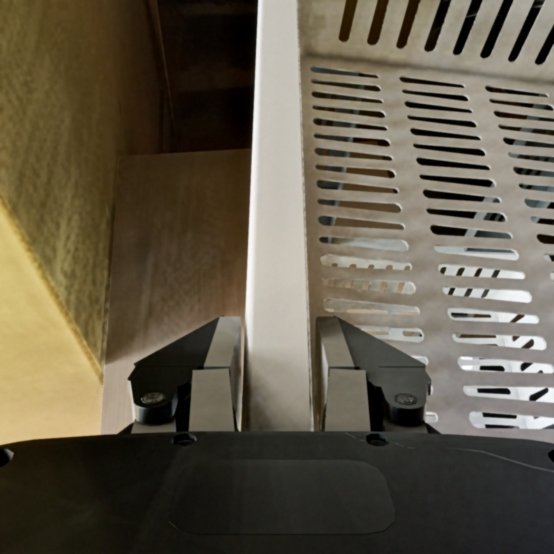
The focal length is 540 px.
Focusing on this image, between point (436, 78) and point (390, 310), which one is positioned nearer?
point (436, 78)

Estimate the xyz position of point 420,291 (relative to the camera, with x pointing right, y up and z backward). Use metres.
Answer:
(0.066, -0.006, -0.249)

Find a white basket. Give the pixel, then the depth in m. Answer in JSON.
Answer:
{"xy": [273, 279], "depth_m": 0.147}

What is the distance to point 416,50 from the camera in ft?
1.12

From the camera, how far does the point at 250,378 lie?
0.427ft

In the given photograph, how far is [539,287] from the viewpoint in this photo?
0.26 meters

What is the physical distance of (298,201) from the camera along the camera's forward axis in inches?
6.48

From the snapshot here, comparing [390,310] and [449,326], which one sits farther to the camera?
[390,310]

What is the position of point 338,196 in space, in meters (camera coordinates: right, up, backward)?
(0.031, 0.041, -0.276)

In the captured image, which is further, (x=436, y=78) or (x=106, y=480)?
(x=436, y=78)

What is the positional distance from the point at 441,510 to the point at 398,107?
0.992ft

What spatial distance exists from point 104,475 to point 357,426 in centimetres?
4.9

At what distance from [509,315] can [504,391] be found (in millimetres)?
870

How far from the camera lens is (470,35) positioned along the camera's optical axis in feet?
1.10

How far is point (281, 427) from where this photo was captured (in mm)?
124

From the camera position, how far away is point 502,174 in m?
0.30

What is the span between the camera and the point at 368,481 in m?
0.06

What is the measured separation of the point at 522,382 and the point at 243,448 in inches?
7.71
